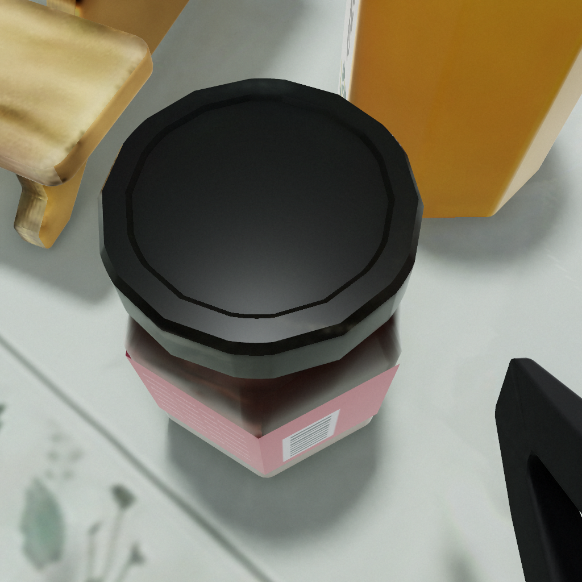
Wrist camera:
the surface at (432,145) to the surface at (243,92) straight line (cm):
7.1
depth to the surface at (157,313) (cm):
9.6
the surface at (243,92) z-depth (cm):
11.7
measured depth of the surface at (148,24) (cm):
20.9
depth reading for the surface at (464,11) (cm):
13.2
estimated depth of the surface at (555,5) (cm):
13.0
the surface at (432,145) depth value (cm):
16.9
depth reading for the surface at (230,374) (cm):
10.3
